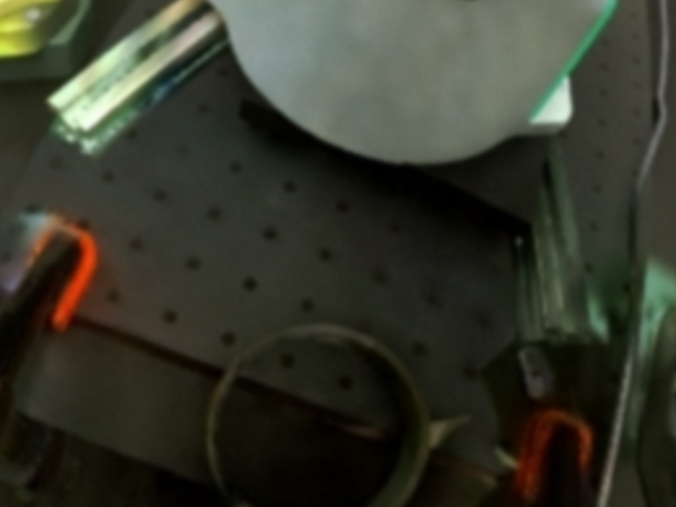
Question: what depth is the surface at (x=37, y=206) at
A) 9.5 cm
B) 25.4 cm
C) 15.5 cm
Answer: B

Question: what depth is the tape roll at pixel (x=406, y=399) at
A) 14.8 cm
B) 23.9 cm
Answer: B

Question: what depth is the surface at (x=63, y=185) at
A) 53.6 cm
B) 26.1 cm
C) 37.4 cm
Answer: B

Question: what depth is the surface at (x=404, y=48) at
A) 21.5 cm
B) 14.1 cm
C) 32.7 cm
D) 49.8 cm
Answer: A

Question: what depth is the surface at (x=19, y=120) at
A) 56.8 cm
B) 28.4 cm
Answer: B

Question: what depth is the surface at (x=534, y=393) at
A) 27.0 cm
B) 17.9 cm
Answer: A

